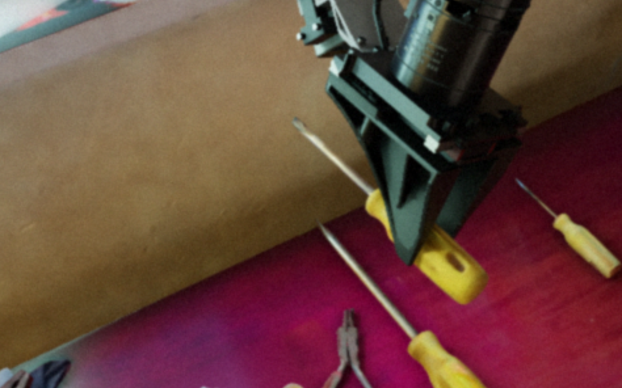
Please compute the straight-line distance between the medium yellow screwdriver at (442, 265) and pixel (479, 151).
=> around 72 mm
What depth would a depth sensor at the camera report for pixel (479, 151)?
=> around 428 mm
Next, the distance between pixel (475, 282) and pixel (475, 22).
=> around 148 mm
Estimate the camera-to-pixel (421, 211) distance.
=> around 448 mm
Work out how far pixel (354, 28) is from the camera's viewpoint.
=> around 465 mm
